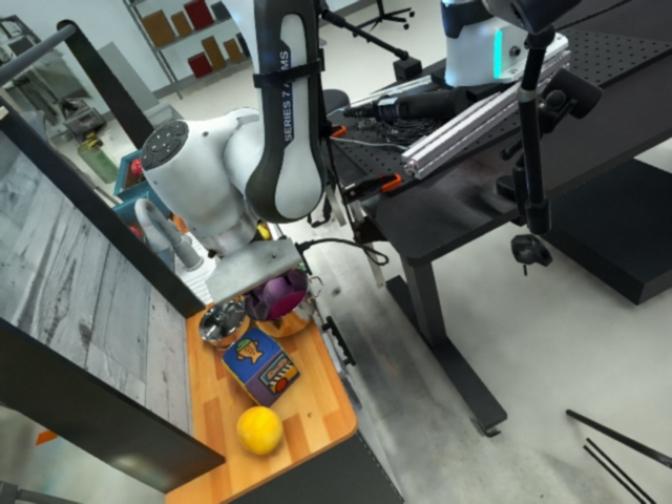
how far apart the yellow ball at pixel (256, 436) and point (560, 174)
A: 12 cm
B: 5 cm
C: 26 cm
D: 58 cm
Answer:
D
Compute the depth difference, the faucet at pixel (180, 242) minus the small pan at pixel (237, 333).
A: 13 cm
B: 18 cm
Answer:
B
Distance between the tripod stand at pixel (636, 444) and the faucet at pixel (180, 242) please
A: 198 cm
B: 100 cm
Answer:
B
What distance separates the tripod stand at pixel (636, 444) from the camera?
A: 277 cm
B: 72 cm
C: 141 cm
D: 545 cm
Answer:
B
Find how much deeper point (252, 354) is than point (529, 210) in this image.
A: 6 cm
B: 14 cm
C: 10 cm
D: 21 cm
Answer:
B
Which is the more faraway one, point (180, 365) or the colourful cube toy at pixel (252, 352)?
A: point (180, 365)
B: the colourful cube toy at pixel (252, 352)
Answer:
A
